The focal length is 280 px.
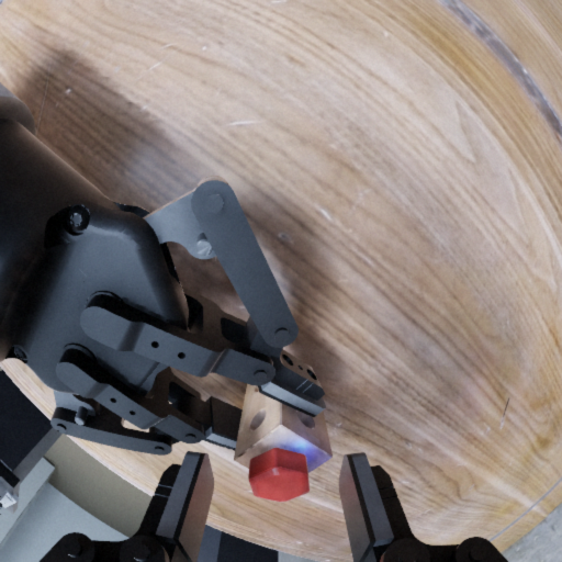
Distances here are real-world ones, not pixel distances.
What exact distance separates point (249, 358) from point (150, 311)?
0.037 metres

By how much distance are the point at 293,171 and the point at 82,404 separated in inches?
5.88

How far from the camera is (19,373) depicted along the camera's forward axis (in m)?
0.165

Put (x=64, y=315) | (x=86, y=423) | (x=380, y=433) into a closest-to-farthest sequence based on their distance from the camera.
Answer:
(x=64, y=315), (x=86, y=423), (x=380, y=433)

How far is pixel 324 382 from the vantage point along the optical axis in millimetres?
162

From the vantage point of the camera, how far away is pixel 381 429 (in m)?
0.172

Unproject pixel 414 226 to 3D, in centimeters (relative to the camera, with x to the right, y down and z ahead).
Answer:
(7.3, -3.0, 14.2)

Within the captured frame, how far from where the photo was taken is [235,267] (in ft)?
0.263

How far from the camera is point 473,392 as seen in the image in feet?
0.551

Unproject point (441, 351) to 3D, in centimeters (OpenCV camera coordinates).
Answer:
(10.3, 4.6, 15.9)

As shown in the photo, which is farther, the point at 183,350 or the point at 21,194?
the point at 183,350

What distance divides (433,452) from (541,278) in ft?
0.532

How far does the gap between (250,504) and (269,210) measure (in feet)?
0.768

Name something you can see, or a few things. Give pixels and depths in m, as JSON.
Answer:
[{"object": "red screw", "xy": [282, 469], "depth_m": 0.086}]

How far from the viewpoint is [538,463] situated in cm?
20.4

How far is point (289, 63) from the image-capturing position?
0.122 m

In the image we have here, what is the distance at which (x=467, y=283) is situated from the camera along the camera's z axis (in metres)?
0.150

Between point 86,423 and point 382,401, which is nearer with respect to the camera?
point 86,423
